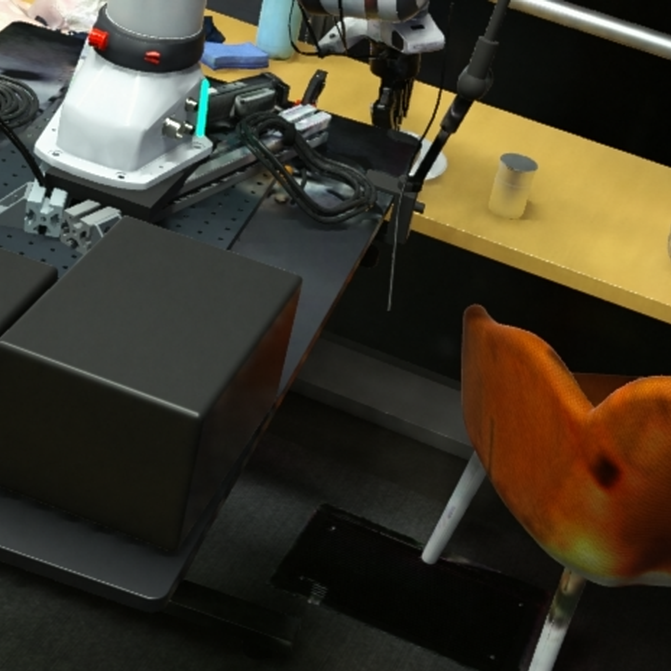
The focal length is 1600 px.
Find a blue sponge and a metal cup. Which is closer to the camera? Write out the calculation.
Blue sponge: at (224, 52), depth ≈ 263.5 cm
Metal cup: at (505, 197), depth ≈ 236.3 cm
Depths: 236.3 < 263.5
Closer to the camera: metal cup
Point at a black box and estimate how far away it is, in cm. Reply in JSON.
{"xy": [180, 353], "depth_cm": 137.1}
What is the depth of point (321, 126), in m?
2.041
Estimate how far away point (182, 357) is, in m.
1.366
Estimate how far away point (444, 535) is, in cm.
279.8
